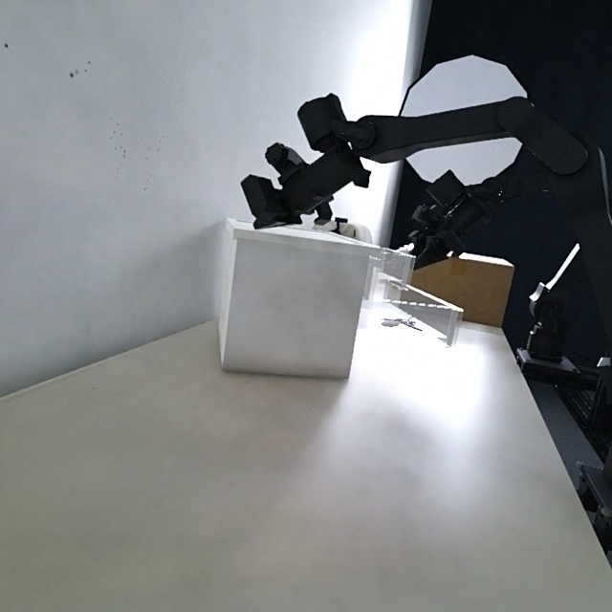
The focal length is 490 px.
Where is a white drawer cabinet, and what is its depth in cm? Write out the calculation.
Pixel: (280, 317)
Endpoints: (221, 293), (462, 312)
Apparent size = √((462 − 221)² + (312 − 293)²) = 242 px
Real size ≈ 43.3 cm
Distance from the camera = focal length × real size ÷ apparent size = 490 × 43.3 ÷ 242 = 87.7 cm
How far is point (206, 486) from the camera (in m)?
0.485
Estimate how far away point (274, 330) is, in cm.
81.6
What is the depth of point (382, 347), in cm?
110.9
